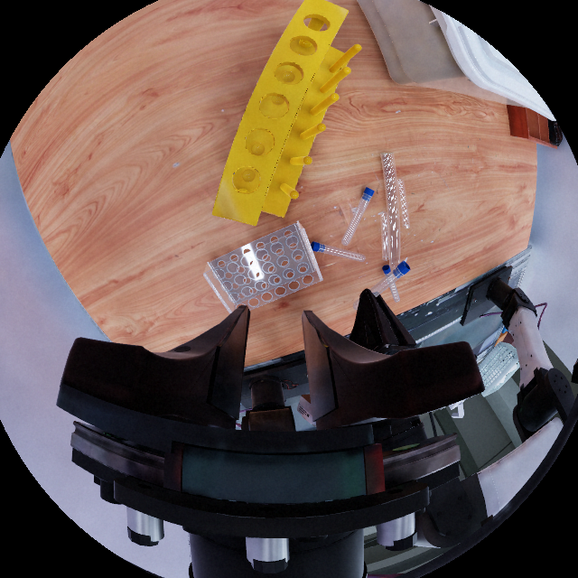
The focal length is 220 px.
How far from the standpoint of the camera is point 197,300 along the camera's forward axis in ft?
1.00

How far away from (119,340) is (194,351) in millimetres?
396

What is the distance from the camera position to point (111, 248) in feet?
0.78

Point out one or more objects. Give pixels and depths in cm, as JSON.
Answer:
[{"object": "clear uncapped test tube", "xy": [386, 234], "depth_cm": 28.3}, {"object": "yellow test tube rack", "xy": [277, 125], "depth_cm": 13.1}, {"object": "clear plastic test tube rack", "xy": [212, 275], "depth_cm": 25.2}, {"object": "small clear test tube", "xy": [401, 192], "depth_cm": 25.3}, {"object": "capped test tube", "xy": [390, 278], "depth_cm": 21.4}, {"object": "large clear test tube", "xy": [392, 216], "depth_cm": 26.5}]

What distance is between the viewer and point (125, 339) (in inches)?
12.76

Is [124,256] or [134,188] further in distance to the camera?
[124,256]

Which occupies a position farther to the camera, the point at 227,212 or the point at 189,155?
the point at 189,155

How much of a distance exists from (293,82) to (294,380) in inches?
18.95

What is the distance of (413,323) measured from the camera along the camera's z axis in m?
0.42

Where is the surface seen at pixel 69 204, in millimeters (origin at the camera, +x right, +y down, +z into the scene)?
(-316, -122, 184)

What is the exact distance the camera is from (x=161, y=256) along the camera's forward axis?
0.26m

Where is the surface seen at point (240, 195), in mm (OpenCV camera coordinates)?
(-38, -73, 157)

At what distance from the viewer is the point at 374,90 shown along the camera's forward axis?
18.1 centimetres

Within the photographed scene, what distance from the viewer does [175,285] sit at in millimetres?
288

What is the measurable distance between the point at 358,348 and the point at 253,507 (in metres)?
0.07

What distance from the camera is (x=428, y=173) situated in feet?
0.82

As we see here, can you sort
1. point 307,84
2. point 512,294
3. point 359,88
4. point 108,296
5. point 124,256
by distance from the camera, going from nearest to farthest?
1. point 307,84
2. point 359,88
3. point 124,256
4. point 108,296
5. point 512,294

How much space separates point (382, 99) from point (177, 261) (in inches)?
13.80
